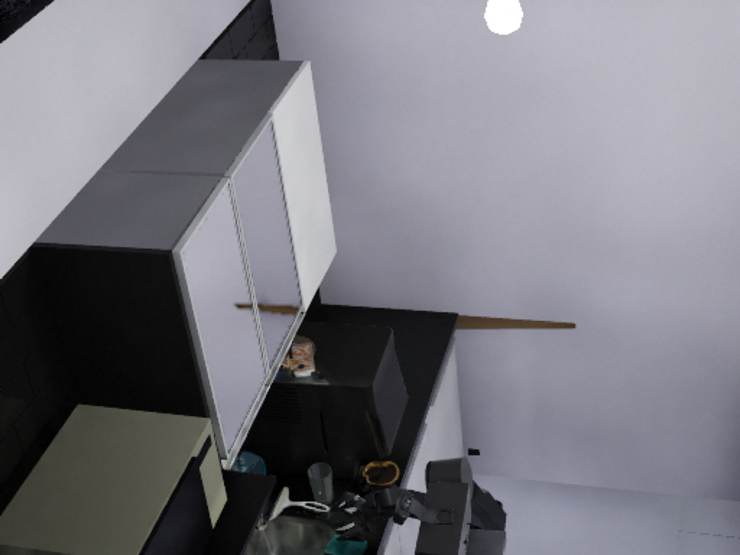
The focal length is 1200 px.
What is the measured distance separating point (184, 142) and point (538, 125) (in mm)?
1481

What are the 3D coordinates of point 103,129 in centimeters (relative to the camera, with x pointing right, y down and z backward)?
(-68.1, -37.8, -305.7)

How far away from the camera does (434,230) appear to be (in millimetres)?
4496

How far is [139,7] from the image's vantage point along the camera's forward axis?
3.208 metres

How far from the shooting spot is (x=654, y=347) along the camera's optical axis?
4.537 m

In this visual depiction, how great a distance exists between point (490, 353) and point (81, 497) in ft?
7.984

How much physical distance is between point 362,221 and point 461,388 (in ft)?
2.779

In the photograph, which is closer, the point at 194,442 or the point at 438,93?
the point at 194,442

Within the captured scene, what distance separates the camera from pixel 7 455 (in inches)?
107.11

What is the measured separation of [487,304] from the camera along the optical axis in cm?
462.3

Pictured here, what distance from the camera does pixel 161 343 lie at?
2824 mm

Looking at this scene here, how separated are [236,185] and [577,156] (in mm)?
1594

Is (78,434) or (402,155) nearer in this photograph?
(78,434)

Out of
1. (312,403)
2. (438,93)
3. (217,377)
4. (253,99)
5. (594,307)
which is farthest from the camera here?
(594,307)

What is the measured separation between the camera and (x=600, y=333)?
4.563 metres

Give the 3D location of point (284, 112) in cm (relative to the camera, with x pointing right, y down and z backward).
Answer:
(-23.7, -45.7, -330.5)

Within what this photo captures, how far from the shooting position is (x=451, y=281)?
4.606 m
